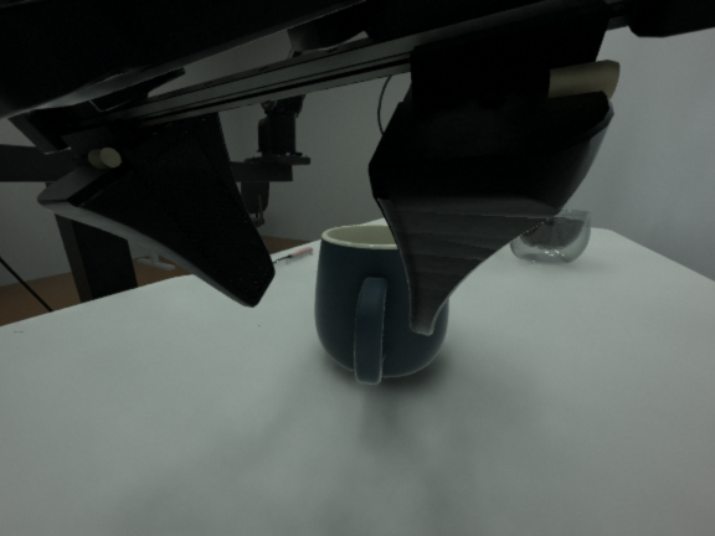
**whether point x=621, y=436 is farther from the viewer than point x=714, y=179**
No.

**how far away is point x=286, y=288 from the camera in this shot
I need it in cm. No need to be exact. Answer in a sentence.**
The depth is 32 cm.

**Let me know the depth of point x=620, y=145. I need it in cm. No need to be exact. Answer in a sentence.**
The depth is 95 cm.

